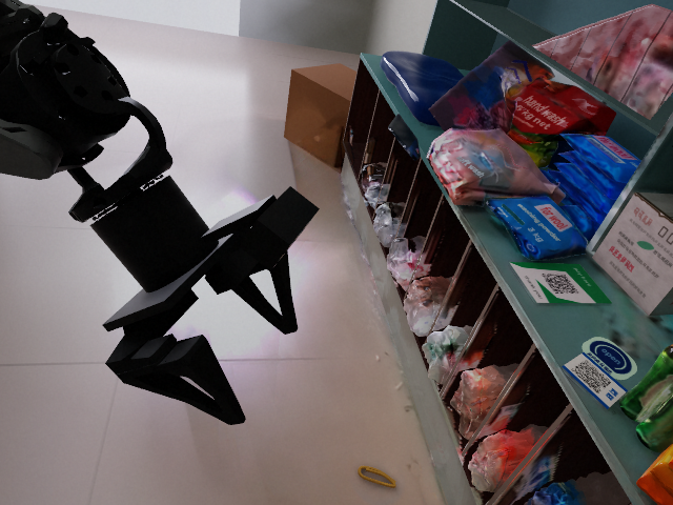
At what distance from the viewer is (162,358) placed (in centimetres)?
27.0

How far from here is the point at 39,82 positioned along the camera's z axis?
0.805 feet

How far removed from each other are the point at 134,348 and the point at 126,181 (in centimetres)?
10.1

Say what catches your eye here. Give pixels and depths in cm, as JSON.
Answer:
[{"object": "green glass bottle", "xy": [656, 427], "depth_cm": 63.0}, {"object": "green qr code card", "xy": [570, 288], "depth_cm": 91.1}, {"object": "pink panel", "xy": [648, 66], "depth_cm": 97.0}, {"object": "pink packaged bag", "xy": [468, 177], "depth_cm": 107.5}, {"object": "blue detergent bag", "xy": [542, 231], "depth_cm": 98.7}]

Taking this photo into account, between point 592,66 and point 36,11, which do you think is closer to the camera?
point 36,11

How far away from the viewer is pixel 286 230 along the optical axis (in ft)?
0.83

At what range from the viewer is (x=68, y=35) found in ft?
0.88

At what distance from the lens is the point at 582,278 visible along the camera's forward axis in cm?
94.7

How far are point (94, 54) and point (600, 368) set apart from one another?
0.81m

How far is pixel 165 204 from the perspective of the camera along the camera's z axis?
0.937 feet

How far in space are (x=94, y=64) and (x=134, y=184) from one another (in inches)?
2.69

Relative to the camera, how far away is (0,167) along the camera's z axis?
25.8 cm

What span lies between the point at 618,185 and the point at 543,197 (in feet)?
0.54

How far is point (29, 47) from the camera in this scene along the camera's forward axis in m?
0.25

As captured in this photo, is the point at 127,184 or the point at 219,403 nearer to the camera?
the point at 127,184

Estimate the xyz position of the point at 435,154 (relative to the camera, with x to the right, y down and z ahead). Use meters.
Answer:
(0.248, -0.245, 1.154)

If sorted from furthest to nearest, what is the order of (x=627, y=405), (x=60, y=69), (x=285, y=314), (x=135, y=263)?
(x=627, y=405) > (x=285, y=314) > (x=135, y=263) > (x=60, y=69)

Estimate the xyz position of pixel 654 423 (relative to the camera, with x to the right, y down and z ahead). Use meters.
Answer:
(0.443, 0.238, 0.634)
